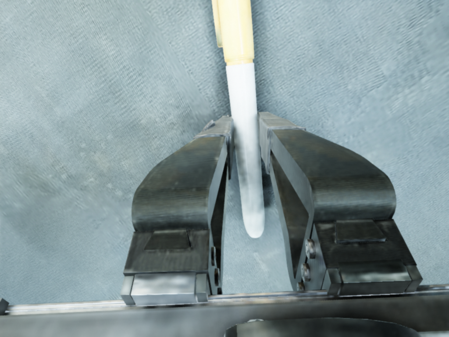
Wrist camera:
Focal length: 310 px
fingertips to the pen cap at (x=236, y=32) (m) = 0.04
